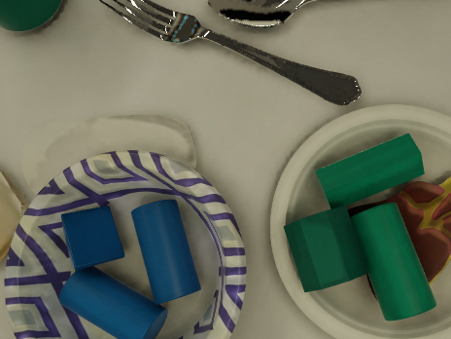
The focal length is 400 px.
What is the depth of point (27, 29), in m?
0.30
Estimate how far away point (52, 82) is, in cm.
30.1
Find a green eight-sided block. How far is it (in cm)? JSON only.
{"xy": [322, 256], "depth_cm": 21.8}
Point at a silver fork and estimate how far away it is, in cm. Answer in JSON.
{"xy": [316, 84], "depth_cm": 27.5}
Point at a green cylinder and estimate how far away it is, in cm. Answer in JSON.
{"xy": [402, 281], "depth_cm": 21.0}
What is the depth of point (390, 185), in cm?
23.9
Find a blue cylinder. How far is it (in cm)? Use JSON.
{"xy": [102, 289], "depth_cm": 24.4}
